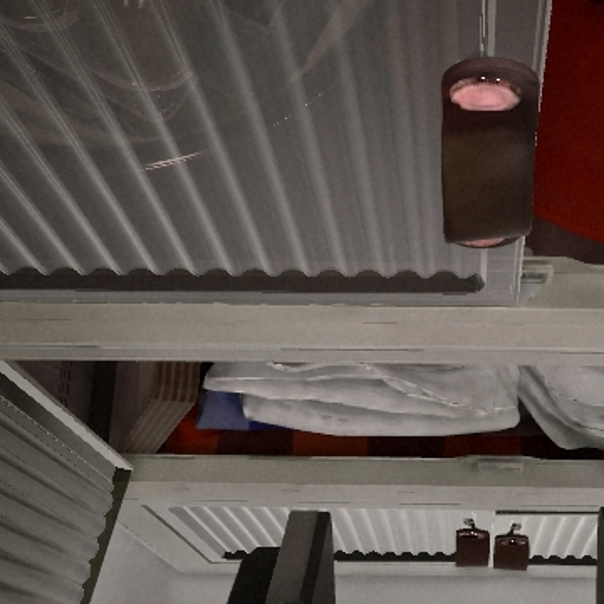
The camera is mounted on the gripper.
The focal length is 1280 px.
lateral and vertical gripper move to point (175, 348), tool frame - Left: 100 mm, then down: 28 mm
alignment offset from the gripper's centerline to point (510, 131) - Right: 9 mm, then up: 61 mm
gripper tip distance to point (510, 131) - 100 mm
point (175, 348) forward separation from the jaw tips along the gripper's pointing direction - 229 mm
